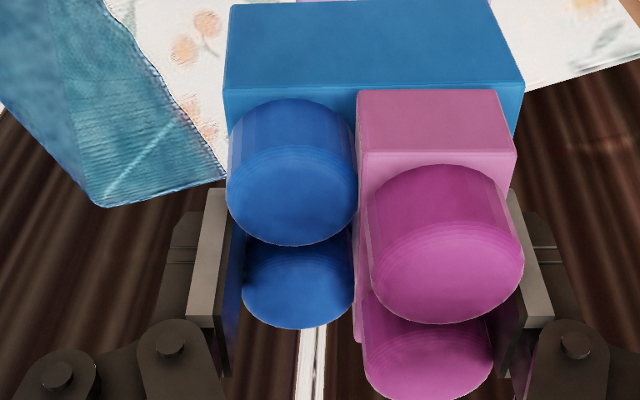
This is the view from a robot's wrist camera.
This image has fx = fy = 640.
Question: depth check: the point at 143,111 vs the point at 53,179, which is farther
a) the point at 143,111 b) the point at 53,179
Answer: b)

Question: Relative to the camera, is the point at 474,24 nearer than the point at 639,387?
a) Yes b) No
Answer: b)

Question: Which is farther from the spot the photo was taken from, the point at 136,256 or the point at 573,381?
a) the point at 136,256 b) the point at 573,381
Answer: a)

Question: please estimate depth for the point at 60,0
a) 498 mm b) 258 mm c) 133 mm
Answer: a)

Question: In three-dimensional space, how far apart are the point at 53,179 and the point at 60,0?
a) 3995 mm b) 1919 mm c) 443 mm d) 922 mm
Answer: c)

